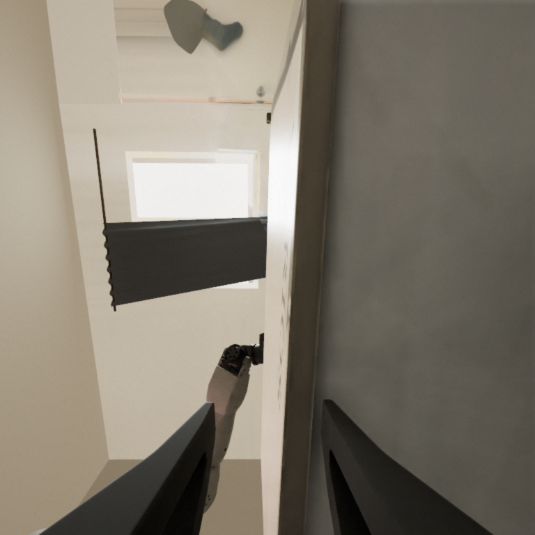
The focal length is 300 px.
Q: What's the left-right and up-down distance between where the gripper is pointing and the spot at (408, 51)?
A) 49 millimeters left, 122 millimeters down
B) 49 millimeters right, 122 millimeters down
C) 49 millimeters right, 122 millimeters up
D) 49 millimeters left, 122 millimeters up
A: C
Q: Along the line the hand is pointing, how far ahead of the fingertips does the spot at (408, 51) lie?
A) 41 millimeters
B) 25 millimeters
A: A
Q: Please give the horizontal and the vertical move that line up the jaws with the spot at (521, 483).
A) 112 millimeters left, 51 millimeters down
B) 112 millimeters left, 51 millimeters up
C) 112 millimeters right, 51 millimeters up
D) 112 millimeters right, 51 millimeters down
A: D
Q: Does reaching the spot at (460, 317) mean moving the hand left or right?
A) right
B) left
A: A
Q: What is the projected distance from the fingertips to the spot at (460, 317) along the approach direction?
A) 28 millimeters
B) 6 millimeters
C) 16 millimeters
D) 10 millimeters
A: A
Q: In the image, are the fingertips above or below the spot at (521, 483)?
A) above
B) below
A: A
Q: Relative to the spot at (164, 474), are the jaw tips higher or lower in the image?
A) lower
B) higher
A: B
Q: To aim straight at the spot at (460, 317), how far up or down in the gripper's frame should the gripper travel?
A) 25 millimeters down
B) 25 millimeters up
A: B
